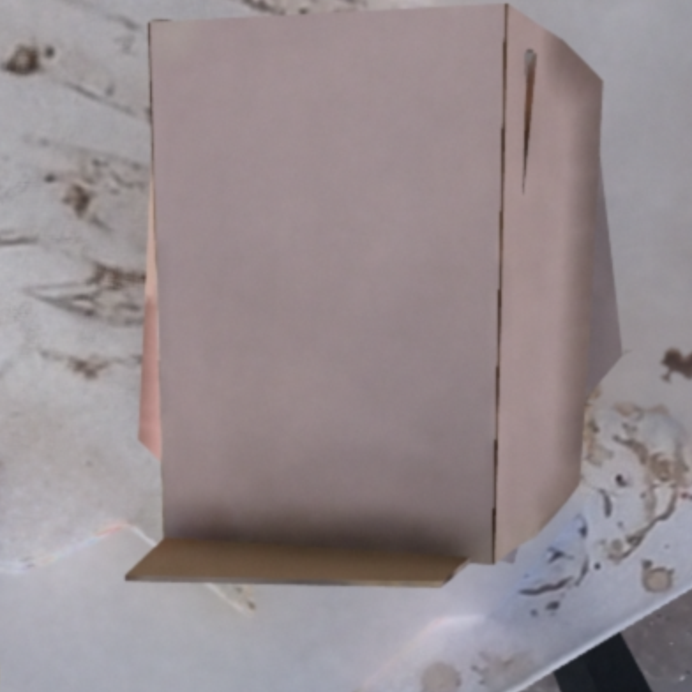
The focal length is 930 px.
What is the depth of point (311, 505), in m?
0.167
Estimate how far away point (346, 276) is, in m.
0.154
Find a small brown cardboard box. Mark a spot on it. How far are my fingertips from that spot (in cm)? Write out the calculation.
Where the fingertips would meet: pixel (417, 633), depth ≈ 10.2 cm
Small brown cardboard box: pixel (398, 163), depth ≈ 14.8 cm
Ahead = object depth − fingertip depth = 14.8 − 10.2 = 4.6 cm
Right of the fingertips ≈ 0.1 cm
Down from the fingertips ≈ -6.3 cm
Total distance = √(ahead² + right² + down²) = √(4.6² + 0.1² + (-6.3)²) = 7.8 cm
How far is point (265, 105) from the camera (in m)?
0.150
